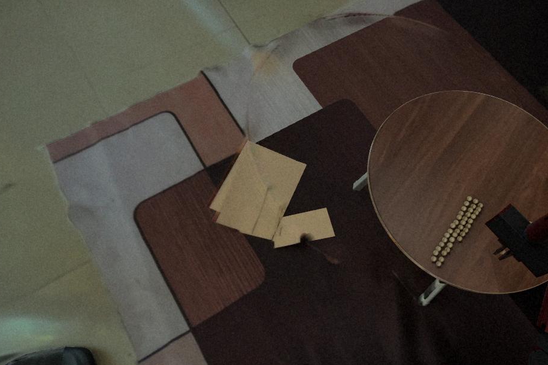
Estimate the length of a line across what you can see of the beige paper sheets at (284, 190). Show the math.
Real size ≈ 30.7 cm
Edge pixels: (265, 238), (297, 160)
Apparent size = √((297 - 265)² + (238 - 160)²) = 84 px
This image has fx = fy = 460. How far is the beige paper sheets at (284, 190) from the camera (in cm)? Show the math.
Depth = focal length · real size / apparent size = 460 · 30.7 / 84 = 168.1 cm
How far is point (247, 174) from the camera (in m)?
1.607
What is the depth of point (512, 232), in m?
1.026
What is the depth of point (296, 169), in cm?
162.5
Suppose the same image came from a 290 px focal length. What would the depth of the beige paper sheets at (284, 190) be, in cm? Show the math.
Depth = focal length · real size / apparent size = 290 · 30.7 / 84 = 106.0 cm
